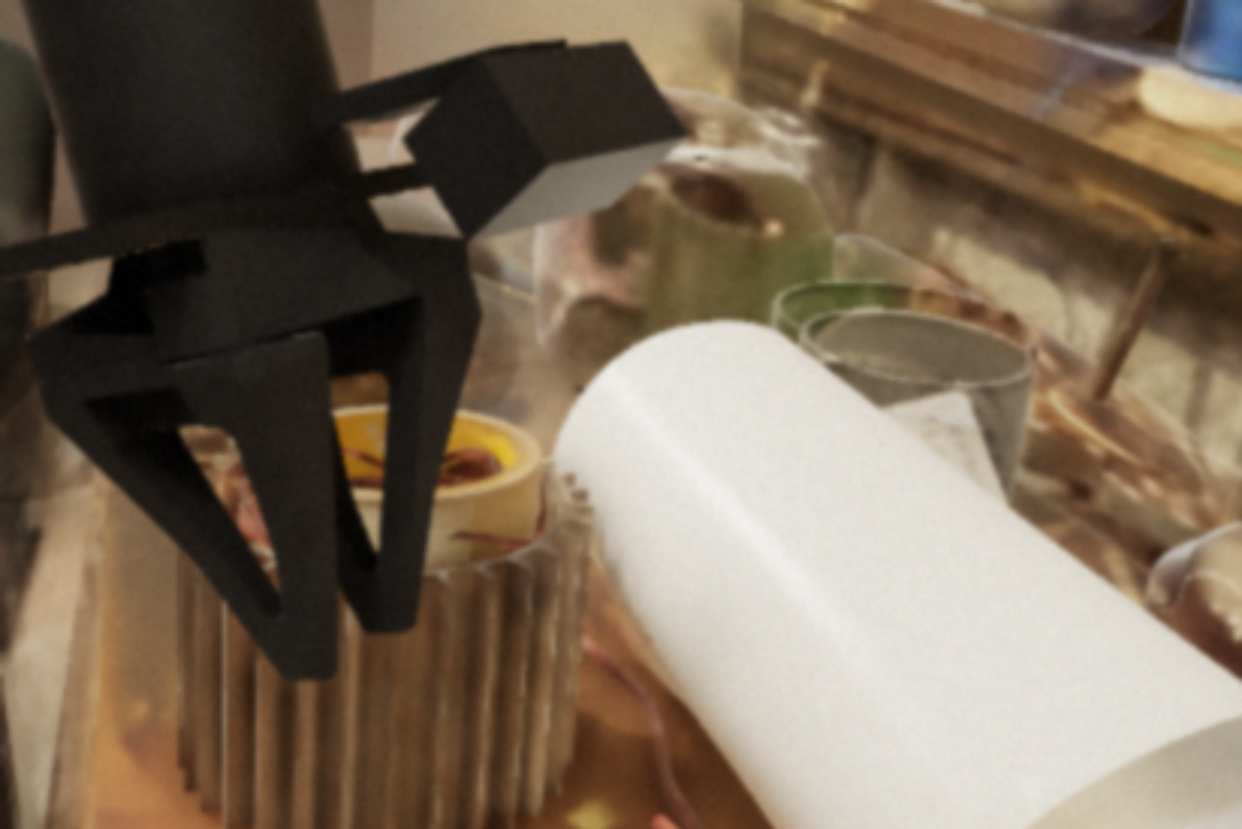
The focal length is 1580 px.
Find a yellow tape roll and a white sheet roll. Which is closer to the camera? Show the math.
Yellow tape roll: at (483, 504), depth ≈ 46.5 cm
White sheet roll: at (948, 827), depth ≈ 38.4 cm
Depths: 38.4 < 46.5
Closer to the camera: white sheet roll
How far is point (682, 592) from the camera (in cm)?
47.7
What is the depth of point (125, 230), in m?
0.275
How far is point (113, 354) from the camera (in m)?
0.310
